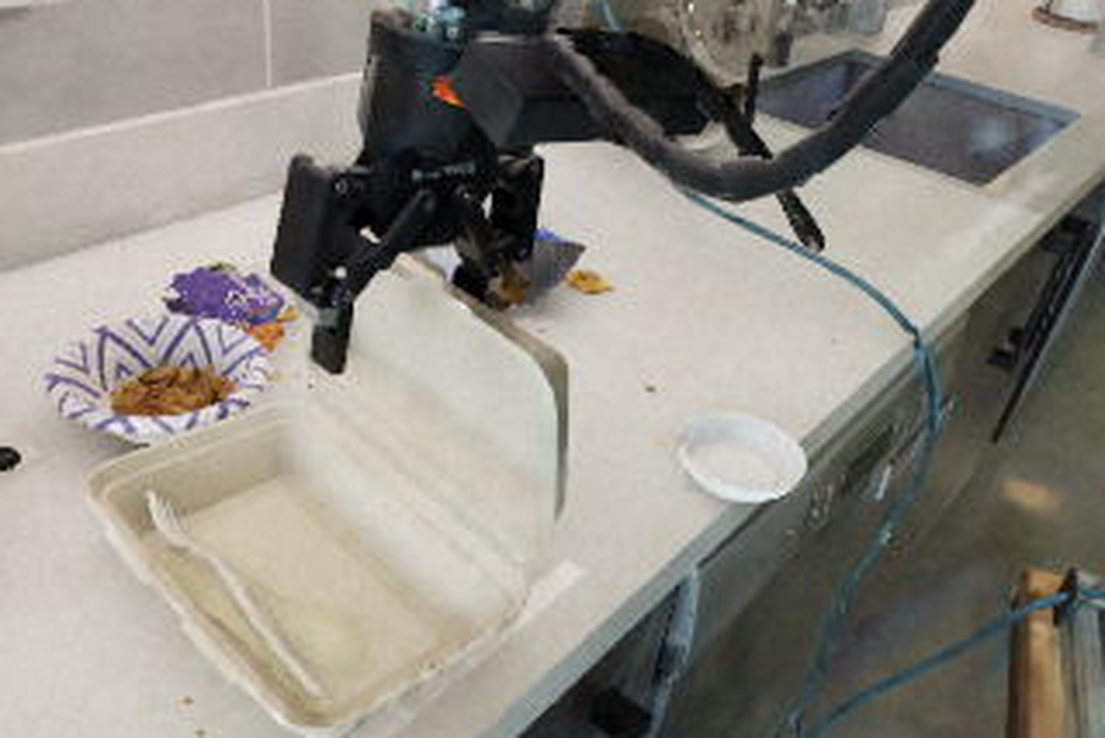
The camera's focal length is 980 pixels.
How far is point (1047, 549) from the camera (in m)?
2.070
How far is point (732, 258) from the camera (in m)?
1.016
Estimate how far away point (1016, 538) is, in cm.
208.7
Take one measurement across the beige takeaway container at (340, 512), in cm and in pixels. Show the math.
Actual span ≈ 22.5 cm
Edges: (195, 643), (536, 338)
Apparent span = √((536 − 195)² + (643 − 338)²) = 457 px
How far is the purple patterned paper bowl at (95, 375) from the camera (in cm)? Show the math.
Actual span ≈ 14.3 cm
Edges: (45, 379), (269, 379)
Apparent span = 269 − 45 = 224 px
Distance = focal length × actual span ÷ apparent span = 980 × 14.3 ÷ 224 = 62.6 cm
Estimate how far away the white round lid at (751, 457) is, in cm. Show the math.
Actual span ≈ 9.0 cm
Edges: (678, 457), (802, 457)
Apparent span = 802 − 678 = 124 px
Distance = focal length × actual span ÷ apparent span = 980 × 9.0 ÷ 124 = 71.1 cm
